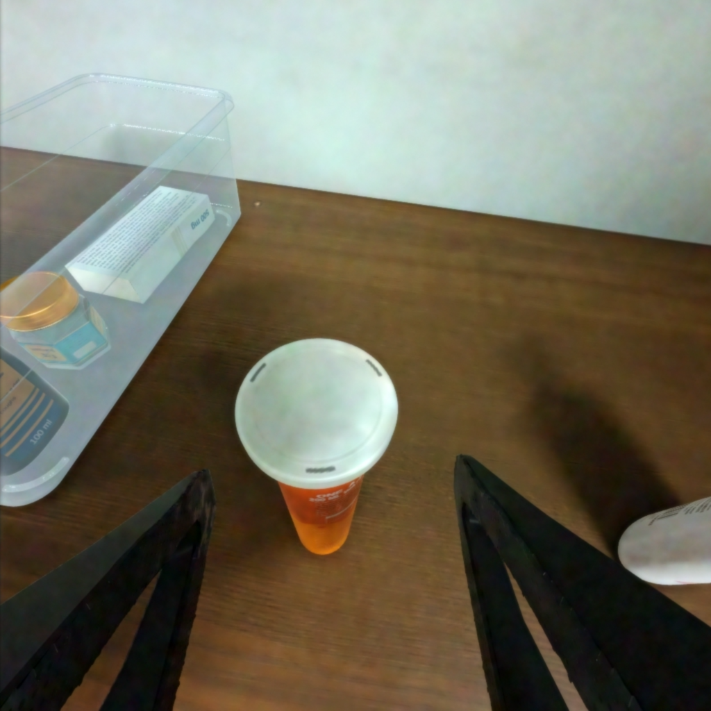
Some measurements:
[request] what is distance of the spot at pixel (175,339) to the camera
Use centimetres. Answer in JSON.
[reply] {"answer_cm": 25.0}
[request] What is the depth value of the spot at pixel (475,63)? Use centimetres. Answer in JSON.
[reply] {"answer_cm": 28.4}
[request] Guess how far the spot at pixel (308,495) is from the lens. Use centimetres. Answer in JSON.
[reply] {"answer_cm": 8.4}
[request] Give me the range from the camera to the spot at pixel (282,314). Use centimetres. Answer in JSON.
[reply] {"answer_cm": 27.1}
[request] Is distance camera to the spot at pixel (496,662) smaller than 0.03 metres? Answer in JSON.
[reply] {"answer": false}
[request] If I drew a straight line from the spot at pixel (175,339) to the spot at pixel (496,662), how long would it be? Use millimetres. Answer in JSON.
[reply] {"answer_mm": 252}
